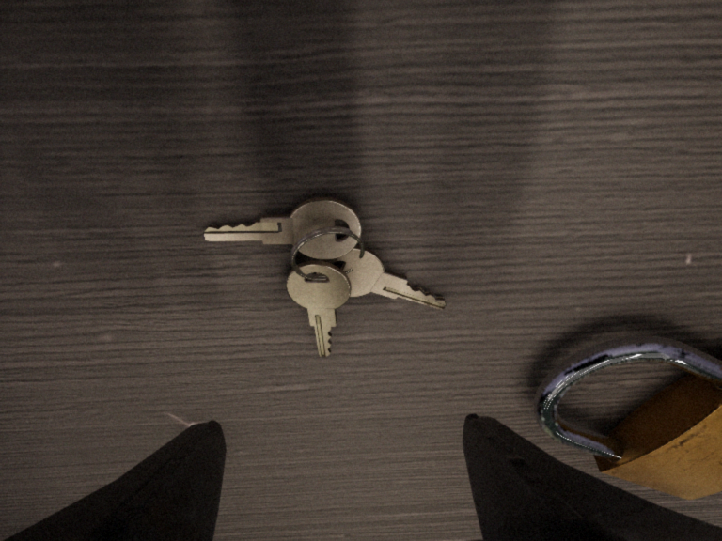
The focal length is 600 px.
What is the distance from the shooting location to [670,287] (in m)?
0.178

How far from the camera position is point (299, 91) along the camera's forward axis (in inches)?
5.19

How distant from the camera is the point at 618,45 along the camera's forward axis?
5.05 inches

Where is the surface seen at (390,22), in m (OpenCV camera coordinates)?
(0.006, -0.051, 0.123)

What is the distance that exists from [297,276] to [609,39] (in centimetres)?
9.3

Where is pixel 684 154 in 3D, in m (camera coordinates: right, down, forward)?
(0.079, -0.028, 0.147)

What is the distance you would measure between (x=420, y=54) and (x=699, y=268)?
0.350ft

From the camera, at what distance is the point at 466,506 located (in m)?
0.263

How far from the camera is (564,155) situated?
0.146 m

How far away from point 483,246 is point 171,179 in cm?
8.3

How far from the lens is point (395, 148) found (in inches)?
5.61

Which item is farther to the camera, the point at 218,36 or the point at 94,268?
the point at 94,268

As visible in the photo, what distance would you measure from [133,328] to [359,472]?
111 mm

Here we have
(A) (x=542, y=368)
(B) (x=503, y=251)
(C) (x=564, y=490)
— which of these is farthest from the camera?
(A) (x=542, y=368)

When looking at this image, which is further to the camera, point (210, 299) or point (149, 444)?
point (149, 444)

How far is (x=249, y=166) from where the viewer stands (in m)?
0.144

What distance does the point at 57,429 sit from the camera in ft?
0.690
